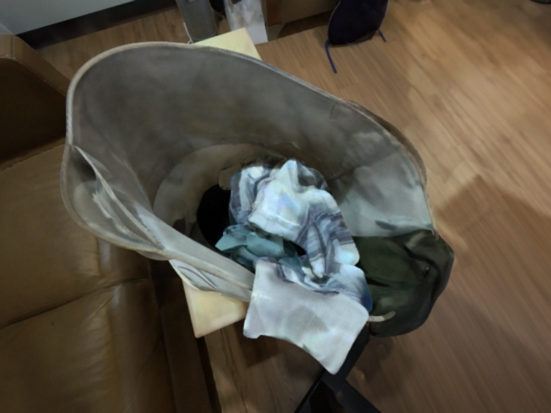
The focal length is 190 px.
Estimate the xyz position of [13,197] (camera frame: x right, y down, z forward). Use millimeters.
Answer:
(-848, -29, 622)

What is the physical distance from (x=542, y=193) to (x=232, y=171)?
5.274 feet

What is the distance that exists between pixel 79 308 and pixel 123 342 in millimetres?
158

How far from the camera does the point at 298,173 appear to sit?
35.1 centimetres

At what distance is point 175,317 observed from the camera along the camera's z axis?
0.717m

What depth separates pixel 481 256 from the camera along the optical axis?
941 millimetres

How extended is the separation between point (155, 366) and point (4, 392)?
0.346m

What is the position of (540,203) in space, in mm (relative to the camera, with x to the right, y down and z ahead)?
(1378, -13, 1001)

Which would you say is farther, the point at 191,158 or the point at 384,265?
the point at 191,158

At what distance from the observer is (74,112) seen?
0.673 feet

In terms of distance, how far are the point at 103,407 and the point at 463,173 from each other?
1708 mm

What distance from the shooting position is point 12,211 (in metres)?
0.606

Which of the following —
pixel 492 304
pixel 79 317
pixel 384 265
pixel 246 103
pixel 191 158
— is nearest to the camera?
pixel 384 265

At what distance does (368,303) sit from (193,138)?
41.2cm

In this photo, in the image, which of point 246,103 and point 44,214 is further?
point 44,214

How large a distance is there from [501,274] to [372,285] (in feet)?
3.734

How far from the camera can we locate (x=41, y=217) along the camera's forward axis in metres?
0.580

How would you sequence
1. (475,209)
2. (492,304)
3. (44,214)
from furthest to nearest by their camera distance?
(475,209), (492,304), (44,214)

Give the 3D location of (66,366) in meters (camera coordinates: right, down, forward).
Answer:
(-0.526, 0.402, 0.484)

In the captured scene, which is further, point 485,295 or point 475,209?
point 475,209

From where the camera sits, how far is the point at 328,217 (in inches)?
12.42

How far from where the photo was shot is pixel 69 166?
18.5 cm

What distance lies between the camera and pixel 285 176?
0.328 meters
